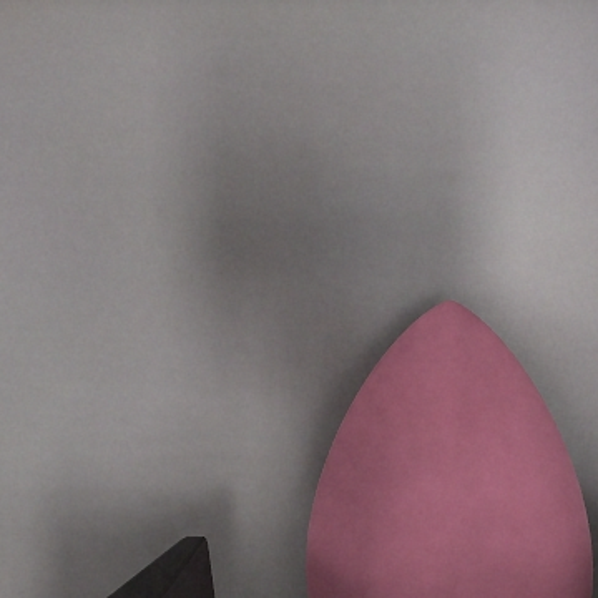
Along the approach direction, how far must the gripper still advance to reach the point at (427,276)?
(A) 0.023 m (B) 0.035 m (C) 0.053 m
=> (B) 0.035 m
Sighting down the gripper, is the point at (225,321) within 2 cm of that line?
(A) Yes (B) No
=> (B) No
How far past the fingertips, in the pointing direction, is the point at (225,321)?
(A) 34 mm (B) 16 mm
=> (A) 34 mm
